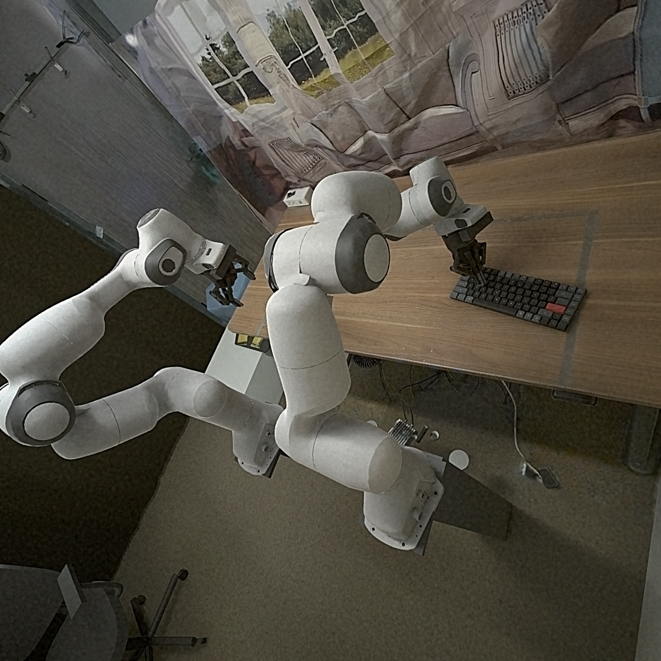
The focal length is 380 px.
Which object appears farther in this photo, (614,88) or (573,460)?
(573,460)

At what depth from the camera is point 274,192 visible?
1873 mm

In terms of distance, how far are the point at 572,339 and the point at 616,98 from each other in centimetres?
64.8

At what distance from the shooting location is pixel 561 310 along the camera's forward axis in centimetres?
88.1

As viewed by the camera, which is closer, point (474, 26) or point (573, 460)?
point (474, 26)

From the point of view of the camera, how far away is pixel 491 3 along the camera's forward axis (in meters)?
0.872

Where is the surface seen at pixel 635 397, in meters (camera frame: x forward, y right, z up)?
(0.746, 0.604, -0.133)

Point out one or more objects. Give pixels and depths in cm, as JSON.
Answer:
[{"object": "black keyboard", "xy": [504, 297], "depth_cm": 97.5}]

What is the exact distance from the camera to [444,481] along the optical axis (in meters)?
0.917

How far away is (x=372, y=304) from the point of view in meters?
1.236

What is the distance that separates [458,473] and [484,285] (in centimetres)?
50.7

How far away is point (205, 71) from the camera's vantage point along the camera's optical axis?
131.4 cm

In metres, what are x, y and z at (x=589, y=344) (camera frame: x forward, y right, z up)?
(0.833, 0.574, -0.031)

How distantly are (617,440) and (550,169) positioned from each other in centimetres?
104.2

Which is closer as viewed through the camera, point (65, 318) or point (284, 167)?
point (65, 318)

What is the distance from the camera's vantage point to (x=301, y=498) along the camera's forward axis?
2038 mm

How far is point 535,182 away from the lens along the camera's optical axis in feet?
3.646

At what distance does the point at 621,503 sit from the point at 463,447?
57.3 cm
